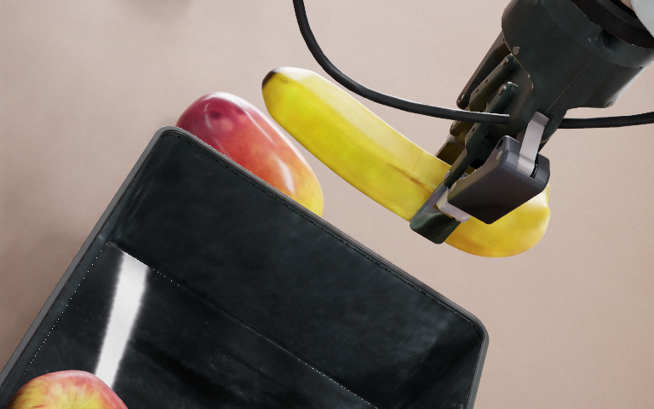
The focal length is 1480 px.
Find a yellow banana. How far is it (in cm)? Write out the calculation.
Location: (314, 112)
Edges: (263, 78), (430, 195)
Span in pixels = sqrt((430 - 263)^2 + (195 - 78)^2) = 204 px
Physical span ≈ 11.4 cm
Distance from the camera = focal length * physical span / span in pixels = 1480 * 11.4 / 204 = 82.7 cm
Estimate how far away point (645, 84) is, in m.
1.502
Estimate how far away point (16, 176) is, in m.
0.951
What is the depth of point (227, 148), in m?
1.008
